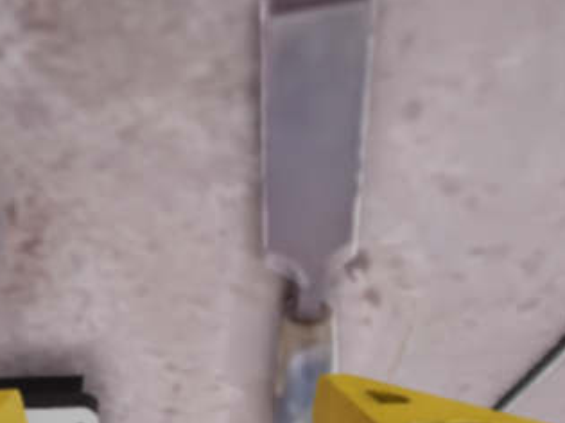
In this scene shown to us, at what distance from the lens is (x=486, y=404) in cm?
32.4

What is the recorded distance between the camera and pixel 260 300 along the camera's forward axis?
0.805ft

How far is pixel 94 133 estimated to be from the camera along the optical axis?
186 millimetres

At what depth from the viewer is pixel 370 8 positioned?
0.628 feet

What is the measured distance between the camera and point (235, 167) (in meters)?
0.211

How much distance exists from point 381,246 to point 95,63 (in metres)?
0.156

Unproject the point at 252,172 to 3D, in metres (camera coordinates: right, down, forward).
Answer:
(-0.017, -0.016, 0.214)

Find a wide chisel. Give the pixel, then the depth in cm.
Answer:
(334, 61), 19.4 cm

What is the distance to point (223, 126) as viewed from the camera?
0.202m

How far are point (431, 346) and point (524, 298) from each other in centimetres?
5.0

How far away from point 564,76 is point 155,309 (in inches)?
7.79

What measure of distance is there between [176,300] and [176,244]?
0.032 m

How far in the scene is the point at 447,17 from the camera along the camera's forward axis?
0.212 m

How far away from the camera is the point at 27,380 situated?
8.80 inches

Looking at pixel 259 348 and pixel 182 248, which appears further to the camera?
pixel 259 348

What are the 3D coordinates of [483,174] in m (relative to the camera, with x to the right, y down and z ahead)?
(0.081, -0.014, 0.248)
